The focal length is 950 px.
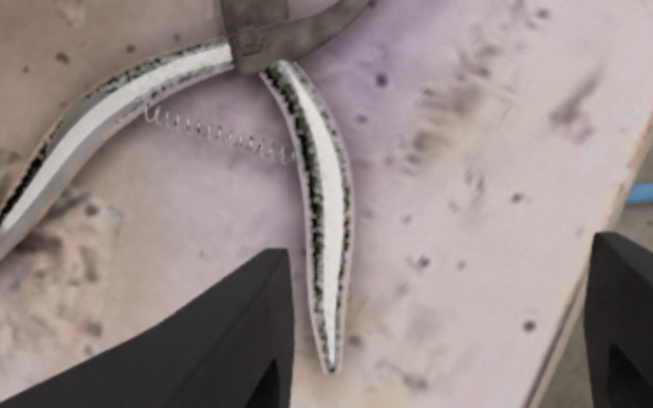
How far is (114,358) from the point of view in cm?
7.8

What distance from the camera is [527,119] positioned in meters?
0.33

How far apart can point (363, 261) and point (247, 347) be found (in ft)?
0.76

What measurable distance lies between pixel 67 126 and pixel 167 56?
41 mm

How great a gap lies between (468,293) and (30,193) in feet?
0.49

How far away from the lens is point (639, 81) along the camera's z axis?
32.5 centimetres

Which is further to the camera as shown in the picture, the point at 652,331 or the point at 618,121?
the point at 618,121

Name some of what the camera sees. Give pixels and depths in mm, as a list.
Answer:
- pruning shears (41, 181): 325 mm

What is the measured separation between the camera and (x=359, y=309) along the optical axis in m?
0.32

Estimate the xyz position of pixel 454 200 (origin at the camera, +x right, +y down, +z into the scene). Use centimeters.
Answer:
(4.4, -0.1, 32.4)

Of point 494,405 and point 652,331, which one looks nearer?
point 652,331

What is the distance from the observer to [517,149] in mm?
325

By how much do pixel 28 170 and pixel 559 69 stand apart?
0.18 metres

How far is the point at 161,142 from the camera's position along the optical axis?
0.34 meters

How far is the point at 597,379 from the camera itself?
10.9 centimetres

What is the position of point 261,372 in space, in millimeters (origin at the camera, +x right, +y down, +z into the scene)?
(-7, 17, 99)

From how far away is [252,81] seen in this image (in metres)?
0.34
